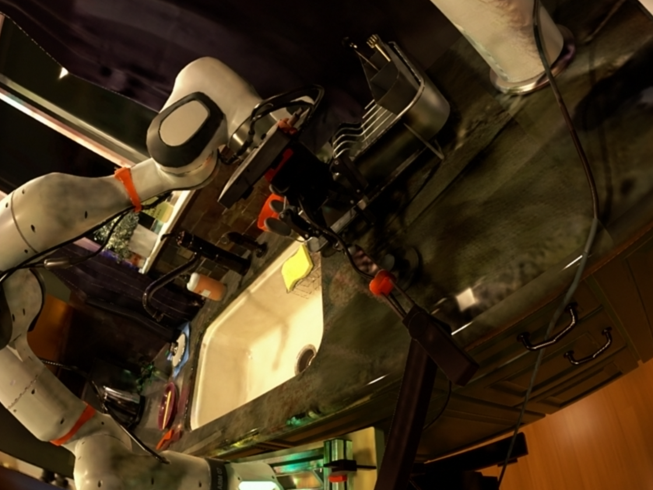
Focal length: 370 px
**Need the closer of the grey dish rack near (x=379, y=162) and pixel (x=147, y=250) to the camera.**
Between the grey dish rack near (x=379, y=162) and pixel (x=147, y=250), the one closer to the camera is the grey dish rack near (x=379, y=162).

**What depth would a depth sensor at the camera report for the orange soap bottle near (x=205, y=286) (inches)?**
Along the camera's viewing axis, the orange soap bottle near (x=205, y=286) is 45.6 inches out.

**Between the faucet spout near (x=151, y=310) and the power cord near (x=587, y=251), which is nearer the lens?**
Measured from the camera, the closer of the power cord near (x=587, y=251) and the faucet spout near (x=151, y=310) is the power cord.

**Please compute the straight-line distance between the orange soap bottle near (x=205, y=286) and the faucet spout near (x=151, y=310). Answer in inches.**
distance from the orange soap bottle near (x=205, y=286) to the faucet spout near (x=151, y=310) is roughly 9.5 inches

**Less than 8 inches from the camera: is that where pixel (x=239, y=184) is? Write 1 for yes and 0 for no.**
0

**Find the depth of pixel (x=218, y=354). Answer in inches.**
The picture puts pixel (x=218, y=354) at a depth of 49.7 inches.

